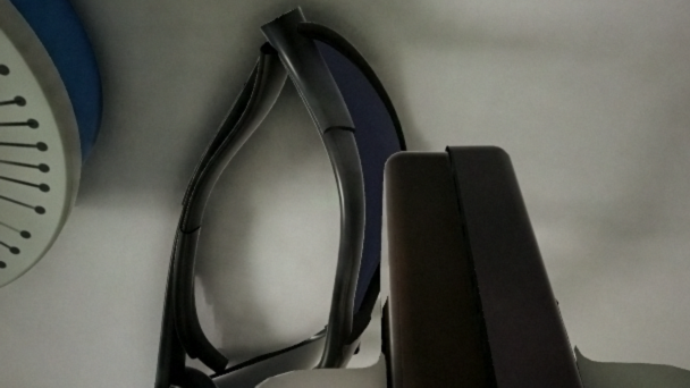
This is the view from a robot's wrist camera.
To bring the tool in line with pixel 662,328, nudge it right.
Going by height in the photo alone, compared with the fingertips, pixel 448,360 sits lower.
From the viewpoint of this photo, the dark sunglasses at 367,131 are 15.3 centimeters away.
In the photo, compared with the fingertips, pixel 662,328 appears lower.
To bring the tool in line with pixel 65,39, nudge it left.
